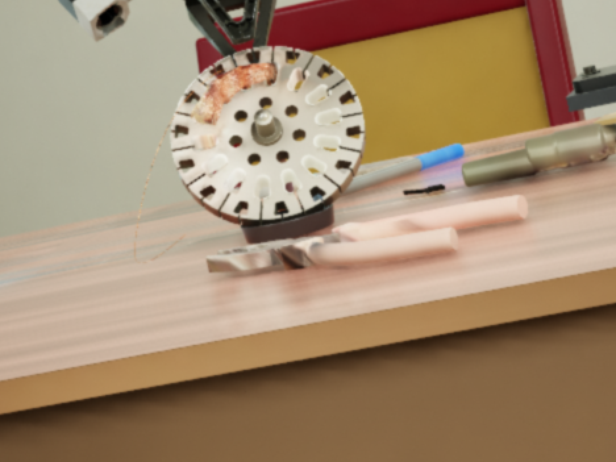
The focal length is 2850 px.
est. distance the slotted disc at (x=215, y=104) to the blue marker pen at (x=383, y=178): 0.18 m
camera distance the blue marker pen at (x=383, y=178) minus the pliers at (x=403, y=228): 0.32 m
depth of pixel (x=327, y=153): 1.86 m
distance from camera to the slotted disc at (x=215, y=104): 1.88 m
pixel (x=321, y=36) distance to camera: 2.81 m
